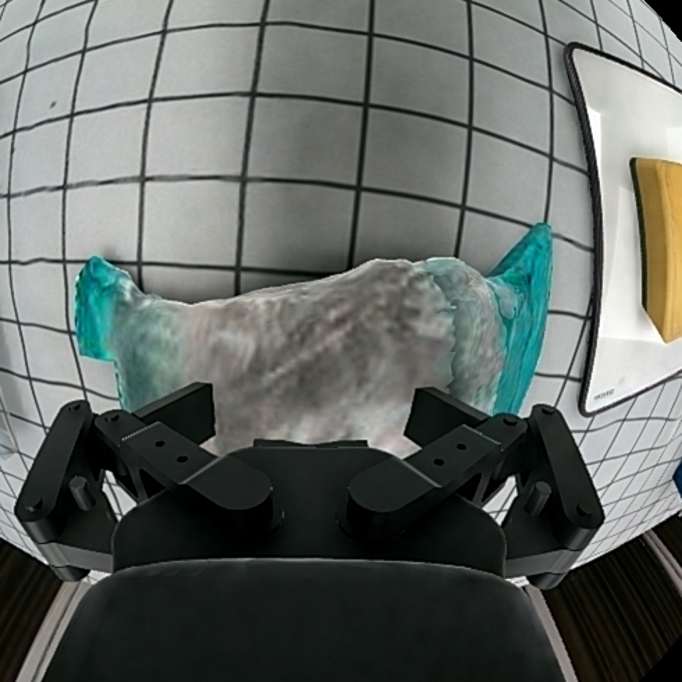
How far is the spot at (425, 137) from where the picture was taken? I need it in cm. Answer in a sentence.
Answer:
From the look of it, the spot at (425, 137) is 12 cm from the camera.
Which of the spot at (110, 455) and the spot at (536, 202) is at the front, depth-wise? Answer in a sentence.
Answer:
Comparing the spot at (110, 455) and the spot at (536, 202), the smaller distance from the camera belongs to the spot at (110, 455).
What's the camera's distance to the spot at (492, 24)? I need it in cm. Answer in a sentence.
Answer:
The spot at (492, 24) lies at roughly 10 cm from the camera.
How far does the spot at (398, 418) lie from the point of view of this shot? I need it in cm. Answer in a sentence.
Answer:
From the look of it, the spot at (398, 418) is 12 cm from the camera.
Would you say the spot at (400, 230) or the spot at (624, 384) is farther from the camera? Answer in a sentence.
Answer:
Of the spot at (400, 230) and the spot at (624, 384), the more remote from the camera is the spot at (624, 384).
